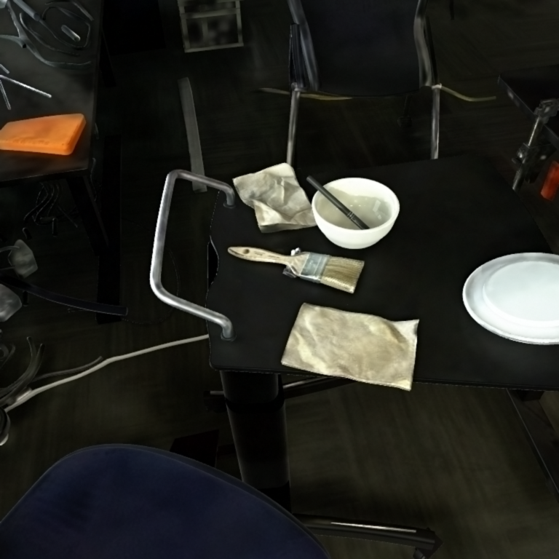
Q: depth of the paint brush @ [317, 269]
[centimetres] Just the number.
A: 85.3
Q: What's the distance to the spot at pixel [404, 252] from the camera position? [centimetres] Just the number.
A: 89.3
Q: Distance between the dark grey pen @ [344, 208] and the paint brush @ [317, 269] please
[centimetres] Just the number.
A: 11.3
Q: Has the beige cloth @ [327, 336] got more than 51 cm of space between it and the camera?
A: Yes
